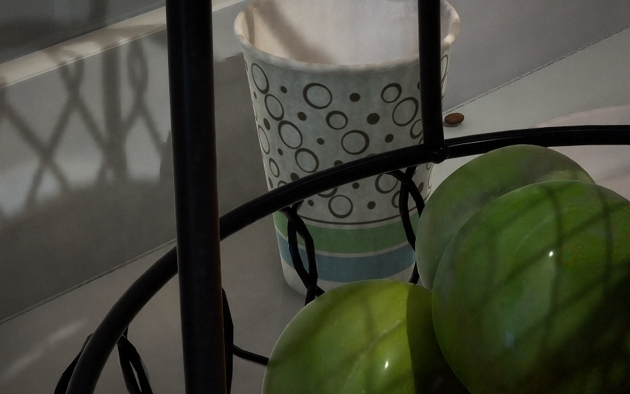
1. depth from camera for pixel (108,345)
About 399 millimetres from the camera.
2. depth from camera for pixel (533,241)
About 399 millimetres from the camera.
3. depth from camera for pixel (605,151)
About 690 millimetres from the camera.
